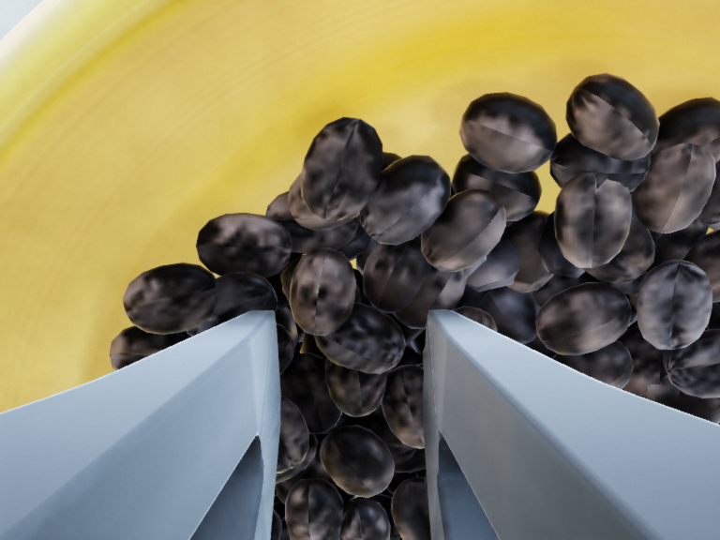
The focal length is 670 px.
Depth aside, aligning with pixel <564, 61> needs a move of 0.023 meters right and 0.032 meters up.
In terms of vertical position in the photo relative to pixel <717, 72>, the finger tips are further down.
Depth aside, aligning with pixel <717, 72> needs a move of 0.039 meters right and 0.031 meters up.
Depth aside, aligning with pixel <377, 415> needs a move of 0.003 meters right and 0.013 meters down.
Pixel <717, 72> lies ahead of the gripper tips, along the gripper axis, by 0.008 meters.
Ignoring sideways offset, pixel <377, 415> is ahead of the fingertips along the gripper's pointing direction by 0.007 meters.
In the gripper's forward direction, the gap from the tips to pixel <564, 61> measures 0.010 meters.
